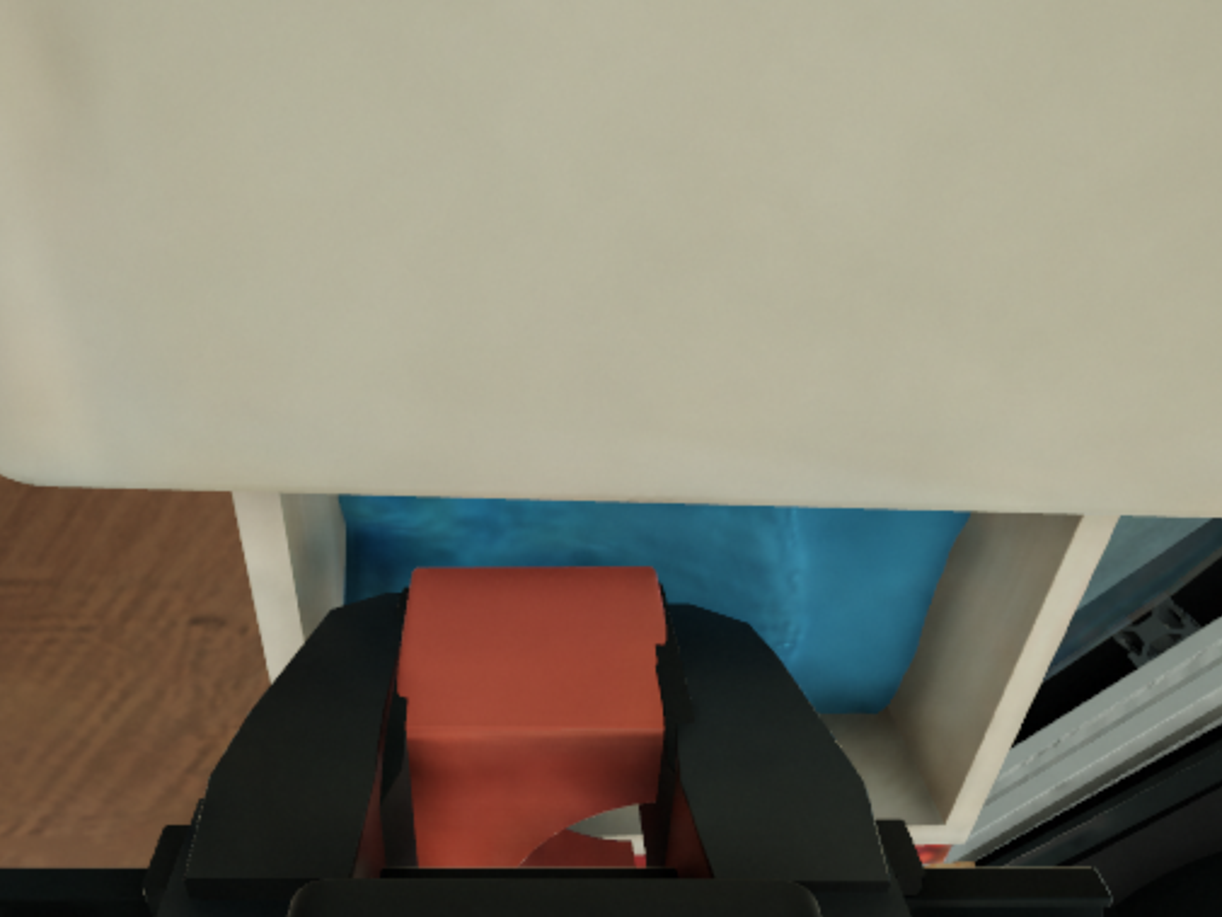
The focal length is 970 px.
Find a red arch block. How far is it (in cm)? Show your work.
Location: (490, 731)
Opposite edges: (407, 717), (663, 717)
Apparent size = 663 − 407 = 256 px
Actual size ≈ 2.5 cm
Depth = focal length × actual size / apparent size = 970 × 2.5 / 256 = 9.5 cm
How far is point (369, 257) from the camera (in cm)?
8.1
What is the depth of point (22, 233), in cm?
7.8
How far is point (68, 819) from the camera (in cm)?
28.0
